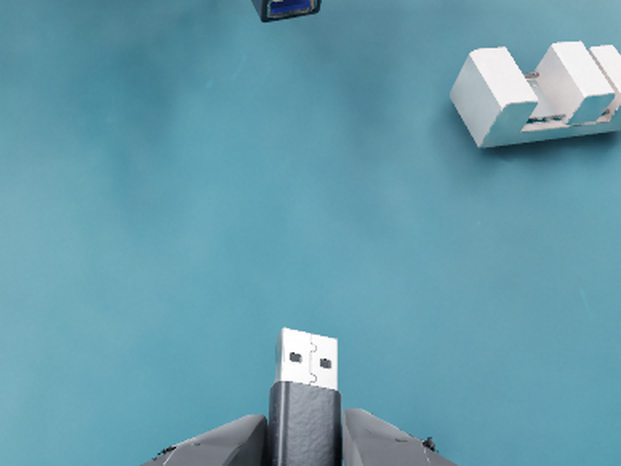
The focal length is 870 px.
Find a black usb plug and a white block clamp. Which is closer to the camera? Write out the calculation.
Black usb plug: at (296, 410), depth ≈ 16.3 cm
White block clamp: at (546, 93), depth ≈ 30.6 cm
Compare the depths: 16.3 < 30.6
Answer: black usb plug
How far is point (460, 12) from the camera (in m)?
0.335
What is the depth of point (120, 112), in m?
0.260
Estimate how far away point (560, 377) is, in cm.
25.2
